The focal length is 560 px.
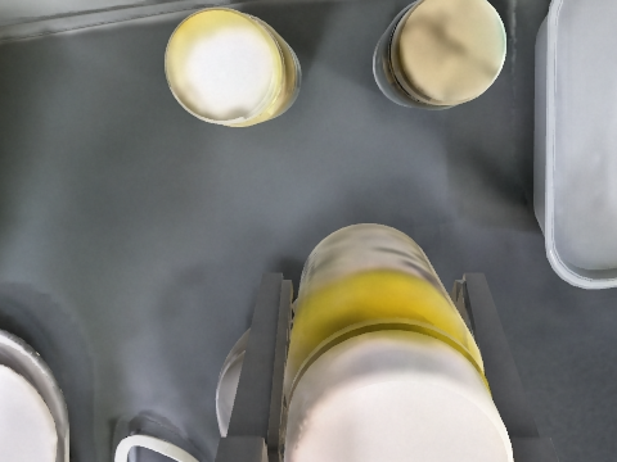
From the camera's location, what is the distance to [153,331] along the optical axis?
258mm

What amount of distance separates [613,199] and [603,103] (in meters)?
0.036

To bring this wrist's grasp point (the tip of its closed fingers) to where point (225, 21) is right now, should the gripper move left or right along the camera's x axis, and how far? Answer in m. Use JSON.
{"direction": "left", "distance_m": 0.037}

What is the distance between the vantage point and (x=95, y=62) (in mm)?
232

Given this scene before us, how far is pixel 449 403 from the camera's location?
2.76 inches

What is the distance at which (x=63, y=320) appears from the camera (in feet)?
0.850

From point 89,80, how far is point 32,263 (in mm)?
85

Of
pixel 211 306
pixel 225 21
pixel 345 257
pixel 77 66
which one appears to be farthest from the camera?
pixel 211 306

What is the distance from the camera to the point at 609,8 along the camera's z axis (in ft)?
0.612

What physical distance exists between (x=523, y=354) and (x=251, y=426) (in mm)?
189

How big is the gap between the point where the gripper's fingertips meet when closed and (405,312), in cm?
3.9

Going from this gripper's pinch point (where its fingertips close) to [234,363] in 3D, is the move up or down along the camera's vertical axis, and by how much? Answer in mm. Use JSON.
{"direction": "down", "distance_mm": 34}

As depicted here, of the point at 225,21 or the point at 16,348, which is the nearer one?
the point at 225,21

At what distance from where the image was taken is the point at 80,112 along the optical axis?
237 mm

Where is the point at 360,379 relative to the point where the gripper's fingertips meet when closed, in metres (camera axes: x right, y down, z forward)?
(-0.008, 0.003, -0.057)

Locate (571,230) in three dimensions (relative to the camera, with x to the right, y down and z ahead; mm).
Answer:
(99, 0, 205)

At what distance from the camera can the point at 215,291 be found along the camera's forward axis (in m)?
0.252

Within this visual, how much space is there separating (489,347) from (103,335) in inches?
7.91

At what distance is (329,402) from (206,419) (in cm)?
21.4

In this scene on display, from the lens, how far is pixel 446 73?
0.503 ft

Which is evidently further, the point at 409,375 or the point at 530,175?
the point at 530,175

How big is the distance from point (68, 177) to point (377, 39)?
0.142 m

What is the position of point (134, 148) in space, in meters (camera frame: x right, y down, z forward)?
(-0.073, -0.035, 0.239)

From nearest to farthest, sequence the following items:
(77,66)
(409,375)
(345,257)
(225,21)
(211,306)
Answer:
1. (409,375)
2. (345,257)
3. (225,21)
4. (77,66)
5. (211,306)

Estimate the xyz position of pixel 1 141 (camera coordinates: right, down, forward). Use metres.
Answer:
(-0.128, -0.037, 0.241)

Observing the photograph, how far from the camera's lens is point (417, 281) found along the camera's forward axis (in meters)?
0.100
